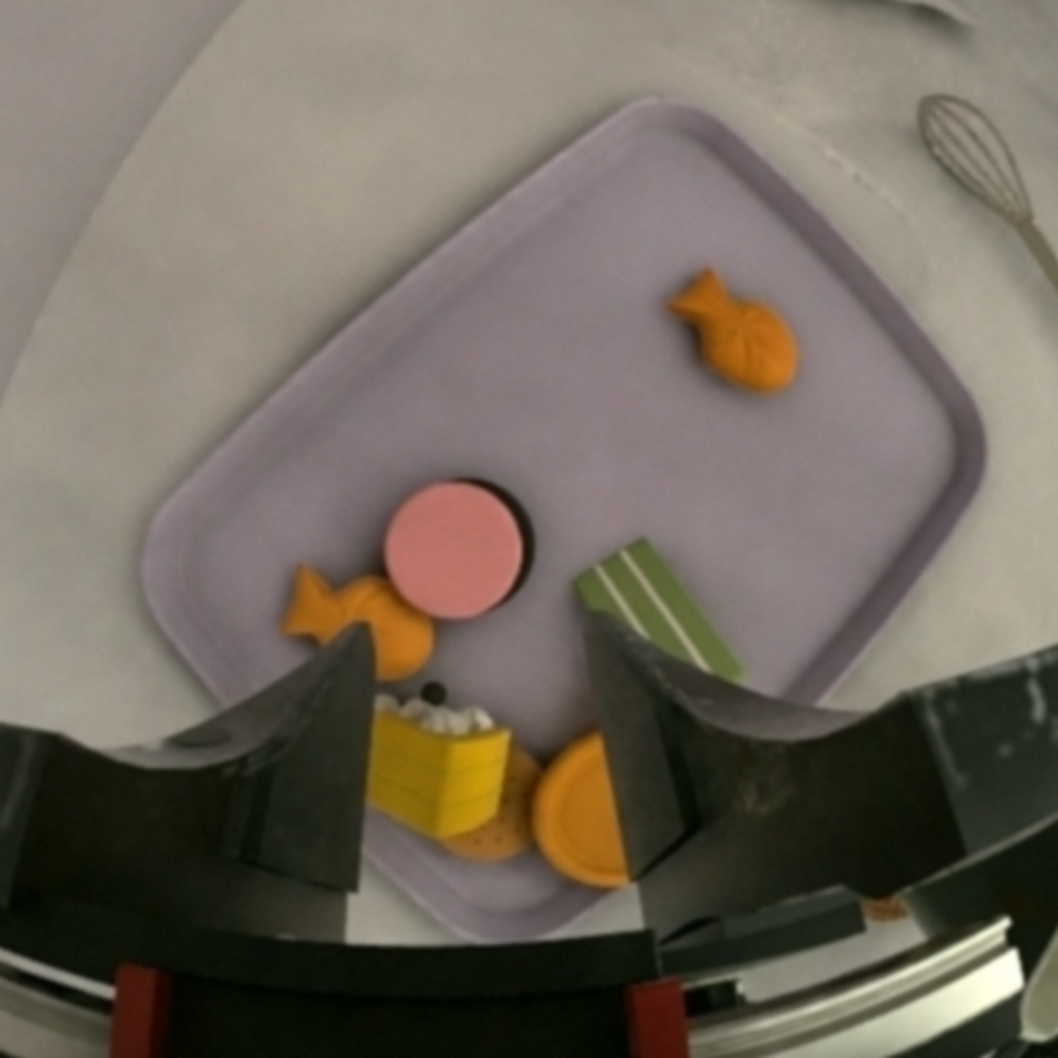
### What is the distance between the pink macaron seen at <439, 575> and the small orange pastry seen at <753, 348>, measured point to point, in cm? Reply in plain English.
Best guess: 13.9 cm.

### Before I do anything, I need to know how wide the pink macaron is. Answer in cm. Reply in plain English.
The pink macaron: about 4.3 cm.

